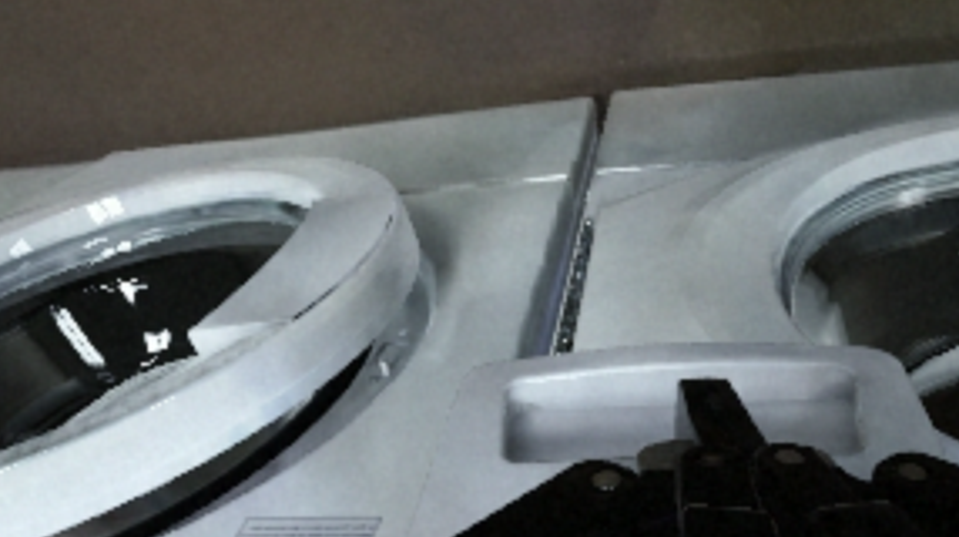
the spot at (876, 404) sideways distance from gripper:
2.2 inches to the right
fingertip distance (the spot at (625, 219)):
14.8 inches
the spot at (876, 404) camera range:
8.2 inches
